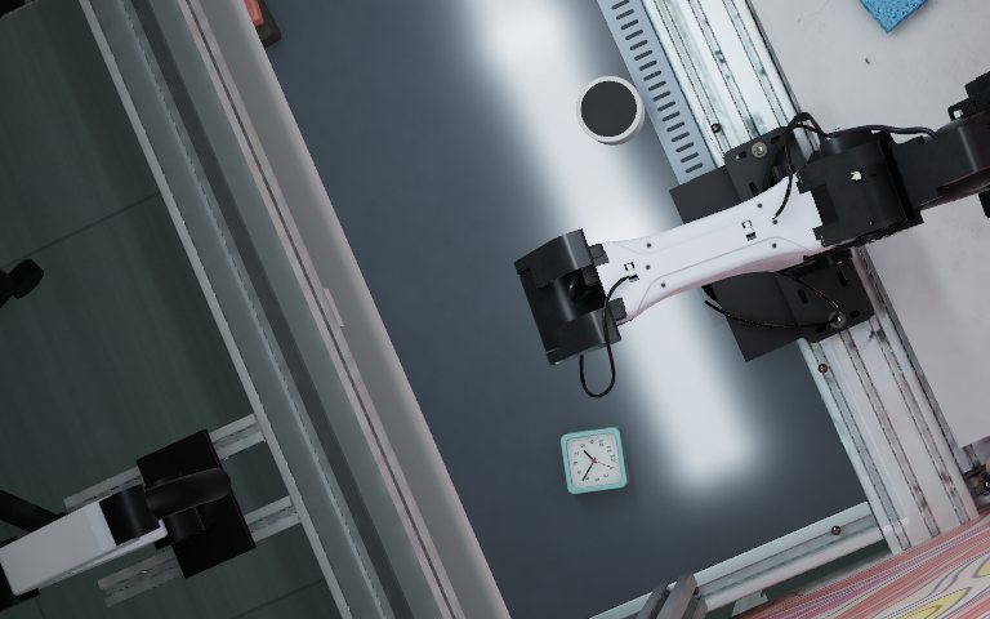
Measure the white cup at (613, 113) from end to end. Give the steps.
True size ≈ 6.6 cm
Opposite edges: (586, 86), (635, 135)
Apparent size = √((635 - 586)² + (135 - 86)²) = 69 px
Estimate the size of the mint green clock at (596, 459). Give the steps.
True size ≈ 6.0 cm
Opposite edges: (564, 464), (626, 455)
Apparent size = √((626 - 564)² + (464 - 455)²) = 63 px
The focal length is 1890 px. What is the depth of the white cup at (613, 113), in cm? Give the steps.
Depth = focal length × true size / apparent size = 1890 × 6.6 / 69 = 180.8 cm
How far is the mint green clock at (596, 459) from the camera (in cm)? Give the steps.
Depth = focal length × true size / apparent size = 1890 × 6.0 / 63 = 180.0 cm
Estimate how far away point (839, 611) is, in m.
1.529
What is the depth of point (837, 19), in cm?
180.4
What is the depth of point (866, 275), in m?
1.801
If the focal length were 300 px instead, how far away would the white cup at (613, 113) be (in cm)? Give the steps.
Depth = focal length × true size / apparent size = 300 × 6.6 / 69 = 28.7 cm
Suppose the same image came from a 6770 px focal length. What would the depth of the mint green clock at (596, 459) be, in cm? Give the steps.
Depth = focal length × true size / apparent size = 6770 × 6.0 / 63 = 644.8 cm
